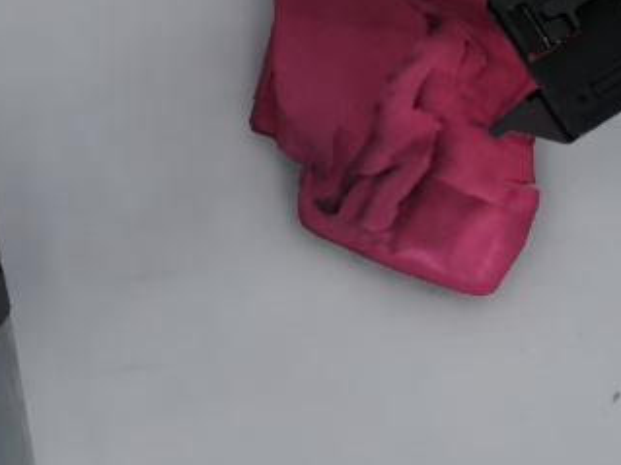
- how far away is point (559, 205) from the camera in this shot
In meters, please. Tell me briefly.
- Approximately 0.773 m.
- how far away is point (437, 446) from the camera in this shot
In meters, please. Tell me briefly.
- Approximately 0.694 m.
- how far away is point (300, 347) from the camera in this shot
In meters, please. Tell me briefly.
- Approximately 0.695 m.
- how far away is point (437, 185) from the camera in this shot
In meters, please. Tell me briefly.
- Approximately 0.719 m.
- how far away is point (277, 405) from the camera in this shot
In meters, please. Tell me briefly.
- Approximately 0.679 m.
